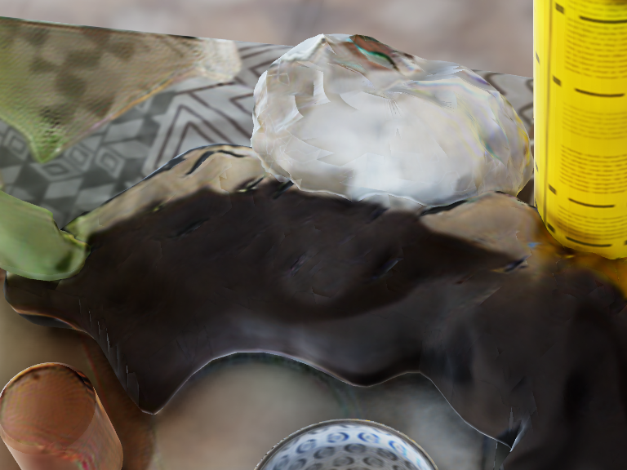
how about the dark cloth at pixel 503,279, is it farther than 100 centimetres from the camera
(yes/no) No
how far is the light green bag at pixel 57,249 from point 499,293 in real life 20.2 centimetres
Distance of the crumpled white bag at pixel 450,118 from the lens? 69.1 centimetres
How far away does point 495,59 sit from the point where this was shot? 183.7 centimetres
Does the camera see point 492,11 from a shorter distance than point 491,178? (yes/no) No
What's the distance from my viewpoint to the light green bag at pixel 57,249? 70.3 centimetres
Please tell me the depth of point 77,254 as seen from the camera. 70.6 centimetres
